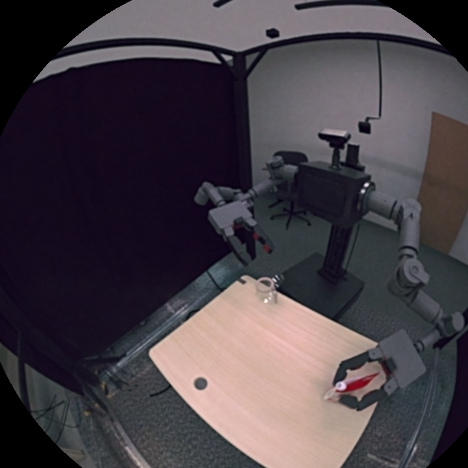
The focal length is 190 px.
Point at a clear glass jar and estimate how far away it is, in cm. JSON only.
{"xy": [265, 296], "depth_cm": 78.1}
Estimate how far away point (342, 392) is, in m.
0.362
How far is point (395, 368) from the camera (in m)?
0.358
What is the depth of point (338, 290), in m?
1.244
